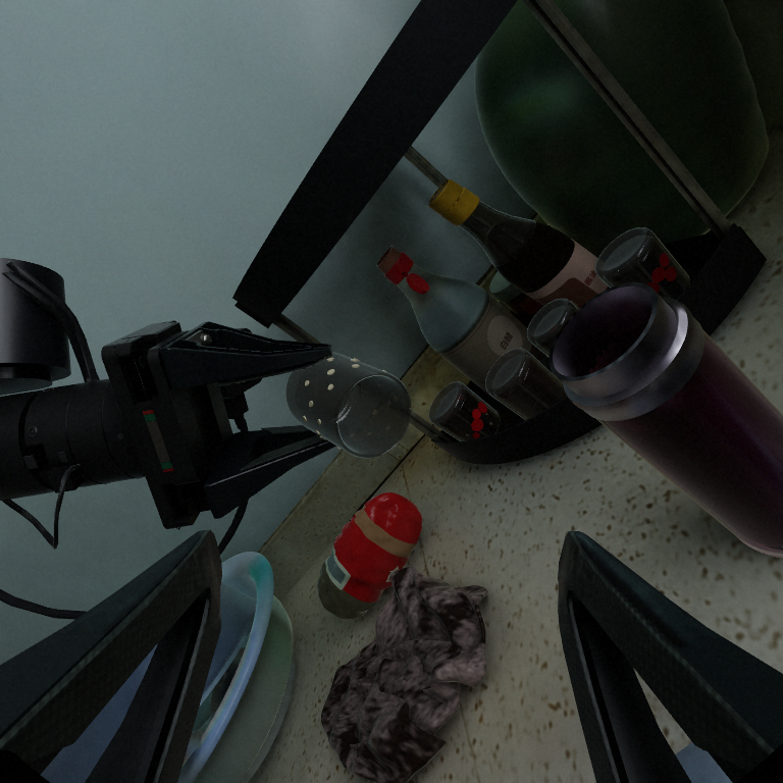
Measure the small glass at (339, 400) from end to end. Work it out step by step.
Real span ≈ 7.1 cm
Edges: (288, 378), (406, 429)
Span in the image = √((406 - 288)² + (429 - 378)²) = 129 px
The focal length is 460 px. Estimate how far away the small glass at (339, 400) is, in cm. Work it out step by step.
Depth = focal length · real span / span in the image = 460 · 7.1 / 129 = 25.3 cm
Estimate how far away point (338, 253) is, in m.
0.60
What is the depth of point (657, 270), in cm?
39.4
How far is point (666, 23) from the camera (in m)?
0.33
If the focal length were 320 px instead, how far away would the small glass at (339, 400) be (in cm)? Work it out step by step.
Depth = focal length · real span / span in the image = 320 · 7.1 / 129 = 17.6 cm
